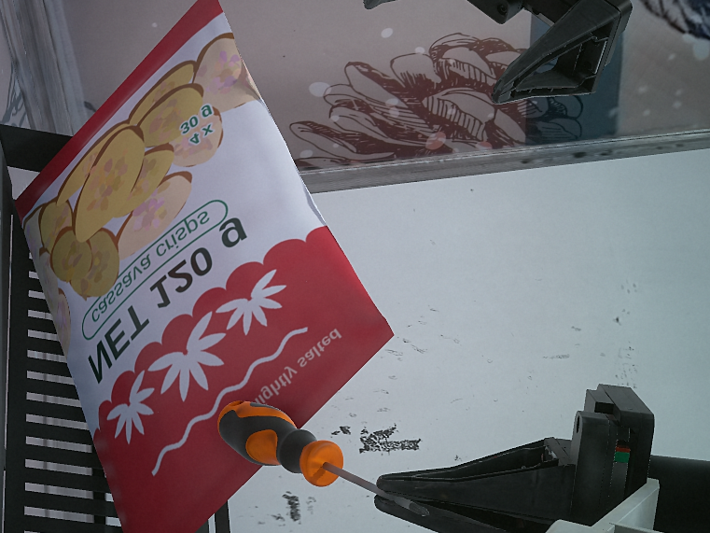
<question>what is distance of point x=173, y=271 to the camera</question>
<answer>Relative to the camera, point x=173, y=271 sits at a depth of 0.83m.</answer>
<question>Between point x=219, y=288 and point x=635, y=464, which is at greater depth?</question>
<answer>Between point x=635, y=464 and point x=219, y=288, the one that lies farther from the camera is point x=219, y=288.</answer>
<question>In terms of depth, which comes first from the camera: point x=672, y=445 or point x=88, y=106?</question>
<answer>In this photo, of point x=672, y=445 and point x=88, y=106, the one closer to the camera is point x=672, y=445.</answer>
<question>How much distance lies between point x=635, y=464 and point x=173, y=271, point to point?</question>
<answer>Point x=635, y=464 and point x=173, y=271 sit about 0.28m from each other.</answer>
